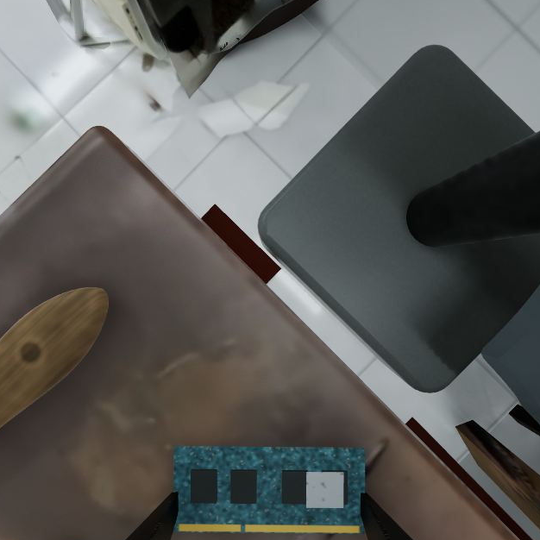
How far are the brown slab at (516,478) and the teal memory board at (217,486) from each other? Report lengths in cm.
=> I get 91.5 centimeters.
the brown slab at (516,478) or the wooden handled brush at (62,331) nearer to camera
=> The wooden handled brush is closer to the camera.
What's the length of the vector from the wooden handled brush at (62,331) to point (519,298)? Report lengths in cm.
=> Around 82.5 centimeters.
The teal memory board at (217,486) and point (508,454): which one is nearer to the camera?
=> I'd say the teal memory board at (217,486).
